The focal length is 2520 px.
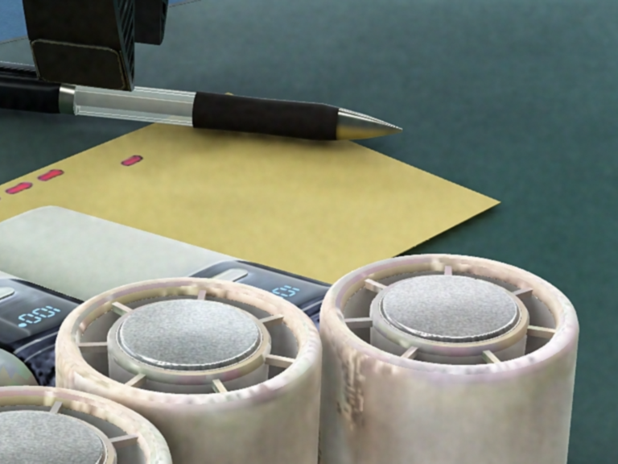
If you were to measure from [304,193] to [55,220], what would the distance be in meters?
0.100

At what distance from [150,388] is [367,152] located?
0.232 meters

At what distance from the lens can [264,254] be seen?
666 mm

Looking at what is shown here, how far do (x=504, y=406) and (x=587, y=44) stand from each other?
12.46 inches

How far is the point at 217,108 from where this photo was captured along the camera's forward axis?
72.6cm

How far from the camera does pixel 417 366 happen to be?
20.14 inches

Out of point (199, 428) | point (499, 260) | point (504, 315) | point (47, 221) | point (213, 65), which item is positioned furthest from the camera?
point (213, 65)

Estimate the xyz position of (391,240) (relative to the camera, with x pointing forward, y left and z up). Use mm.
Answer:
(678, -22, -2)

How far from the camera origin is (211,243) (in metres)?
0.670

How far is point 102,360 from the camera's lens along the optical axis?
1.753 feet

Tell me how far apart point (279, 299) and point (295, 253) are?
13.5cm

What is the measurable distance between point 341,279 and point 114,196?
16.1 cm

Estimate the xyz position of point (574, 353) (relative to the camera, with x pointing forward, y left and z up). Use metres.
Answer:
(0.528, -0.056, -0.025)

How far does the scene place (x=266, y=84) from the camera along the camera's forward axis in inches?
30.34

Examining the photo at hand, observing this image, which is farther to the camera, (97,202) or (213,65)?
(213,65)

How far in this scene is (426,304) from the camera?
1.750ft

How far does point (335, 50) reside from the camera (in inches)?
31.38

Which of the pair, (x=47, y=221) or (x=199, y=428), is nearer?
(x=199, y=428)

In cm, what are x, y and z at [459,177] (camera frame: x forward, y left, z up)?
(72.0, -4.3, 1.6)

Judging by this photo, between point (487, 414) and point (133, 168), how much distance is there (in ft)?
0.717

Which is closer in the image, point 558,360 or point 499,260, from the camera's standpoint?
point 558,360

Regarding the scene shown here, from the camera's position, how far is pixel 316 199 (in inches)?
27.46

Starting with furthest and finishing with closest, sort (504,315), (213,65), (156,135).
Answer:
(213,65)
(156,135)
(504,315)
